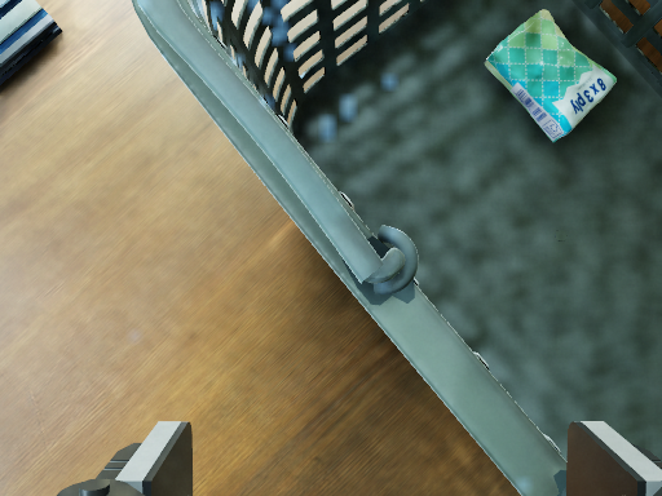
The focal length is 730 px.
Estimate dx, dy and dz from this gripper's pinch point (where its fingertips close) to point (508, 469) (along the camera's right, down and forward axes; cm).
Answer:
(4.3, 1.9, 5.1)

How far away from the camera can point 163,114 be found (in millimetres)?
522

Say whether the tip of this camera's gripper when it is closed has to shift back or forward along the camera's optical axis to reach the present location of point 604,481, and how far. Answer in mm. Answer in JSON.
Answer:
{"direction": "back", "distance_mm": 28}

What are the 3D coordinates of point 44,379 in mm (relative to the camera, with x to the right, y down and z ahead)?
(-194, 89, 492)

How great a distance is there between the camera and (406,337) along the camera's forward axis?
0.23 m

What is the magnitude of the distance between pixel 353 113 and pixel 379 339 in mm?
155

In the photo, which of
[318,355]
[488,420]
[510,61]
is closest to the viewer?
[488,420]

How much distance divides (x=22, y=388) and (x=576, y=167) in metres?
0.40

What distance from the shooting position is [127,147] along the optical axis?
1.698 ft

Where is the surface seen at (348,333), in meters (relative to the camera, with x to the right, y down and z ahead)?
(0.012, 0.059, 0.499)

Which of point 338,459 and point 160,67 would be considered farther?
point 160,67

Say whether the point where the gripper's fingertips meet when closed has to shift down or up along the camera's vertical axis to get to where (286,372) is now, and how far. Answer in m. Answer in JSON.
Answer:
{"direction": "down", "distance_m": 0.036}

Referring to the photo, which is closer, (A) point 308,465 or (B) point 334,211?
(B) point 334,211

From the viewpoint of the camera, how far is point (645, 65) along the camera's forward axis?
0.48 meters

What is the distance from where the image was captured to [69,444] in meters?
0.49

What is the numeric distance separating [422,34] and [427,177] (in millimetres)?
102

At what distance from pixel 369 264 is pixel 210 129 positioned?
1.067ft

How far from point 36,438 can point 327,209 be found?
1.163 feet

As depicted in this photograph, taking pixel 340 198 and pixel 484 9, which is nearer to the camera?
pixel 340 198

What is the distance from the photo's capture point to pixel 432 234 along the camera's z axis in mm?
482

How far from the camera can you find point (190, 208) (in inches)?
20.13

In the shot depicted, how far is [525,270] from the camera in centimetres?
47.8

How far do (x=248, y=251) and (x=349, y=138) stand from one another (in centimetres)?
10.5

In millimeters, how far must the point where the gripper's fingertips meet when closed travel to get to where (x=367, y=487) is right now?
331

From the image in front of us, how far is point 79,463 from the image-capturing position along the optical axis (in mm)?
484

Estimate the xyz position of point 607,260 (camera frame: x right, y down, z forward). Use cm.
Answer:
(18.2, 0.8, 48.0)

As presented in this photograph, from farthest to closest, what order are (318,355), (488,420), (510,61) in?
(318,355)
(510,61)
(488,420)
